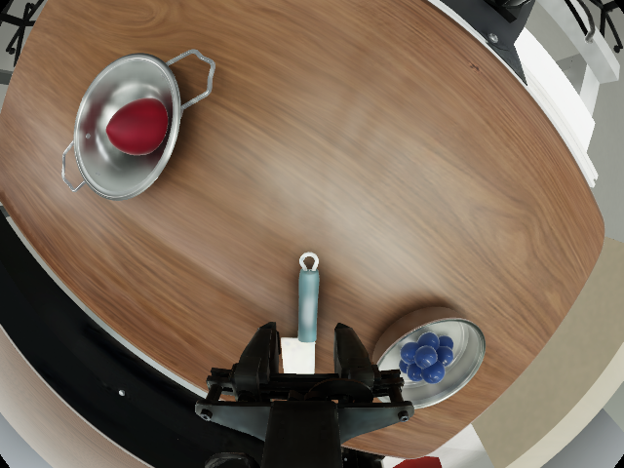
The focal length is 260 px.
[INFO] fingers closest to the knife at pixel (303, 353) or the silver container at pixel (145, 69): knife
[INFO] fingers closest to point (402, 367) or point (73, 255): point (402, 367)
[INFO] Gripper-view vertical move to point (425, 67): up
[INFO] point (425, 67) forward offset from the gripper tips along the gripper's axis (centimeters): 3
[INFO] lateral correction for point (425, 67): right
